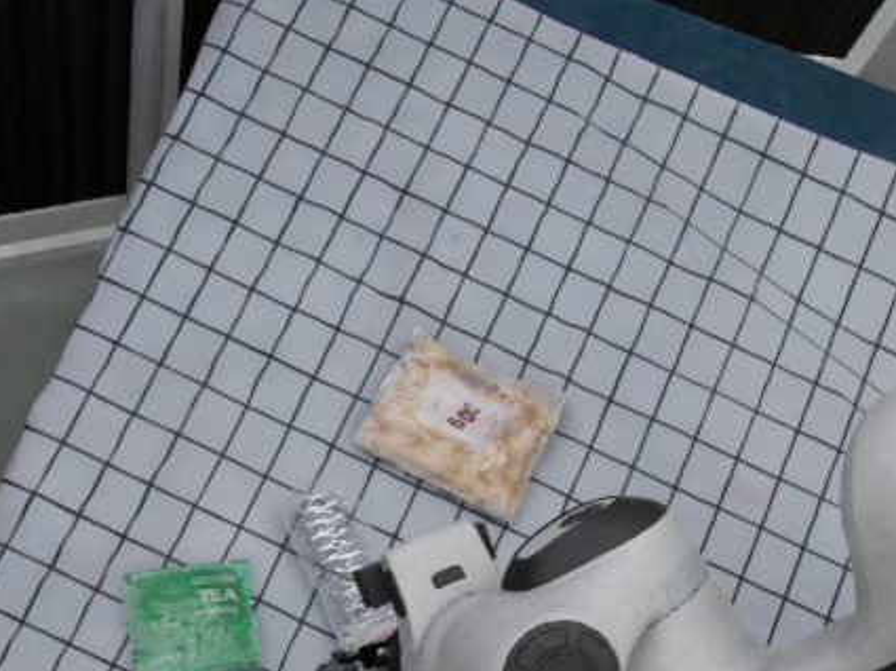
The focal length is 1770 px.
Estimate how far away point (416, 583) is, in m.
1.124
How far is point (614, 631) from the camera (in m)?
1.007
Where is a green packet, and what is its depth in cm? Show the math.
Location: (163, 621)
Opposite edges: (126, 630), (252, 611)
Apparent size = sqrt((252 - 126)^2 + (630 - 611)^2) = 127 px
Actual size: about 9.7 cm
Depth = focal length * actual size / apparent size = 1770 * 9.7 / 127 = 135.2 cm
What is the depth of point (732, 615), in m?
1.070
